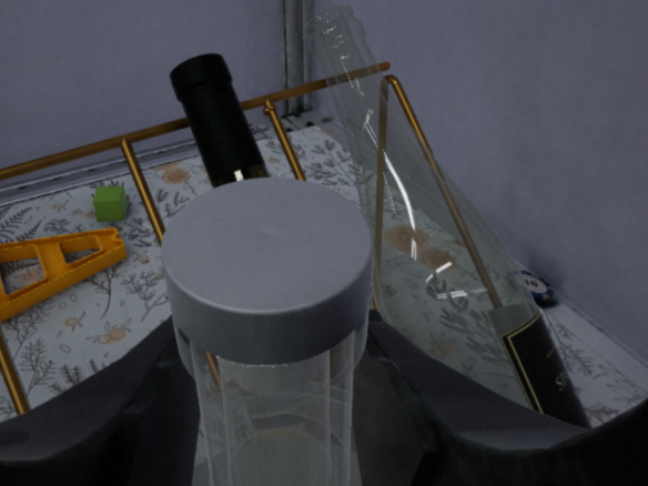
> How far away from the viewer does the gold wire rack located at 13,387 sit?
It's roughly 27 centimetres from the lens.
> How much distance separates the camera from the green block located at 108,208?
About 61 centimetres.
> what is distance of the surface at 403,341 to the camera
12 centimetres.
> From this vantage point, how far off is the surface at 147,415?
8 centimetres, roughly.
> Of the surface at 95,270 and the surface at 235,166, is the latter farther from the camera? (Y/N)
N.
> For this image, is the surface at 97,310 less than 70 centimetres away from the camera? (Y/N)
Y.
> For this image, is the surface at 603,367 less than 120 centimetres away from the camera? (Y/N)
Y.
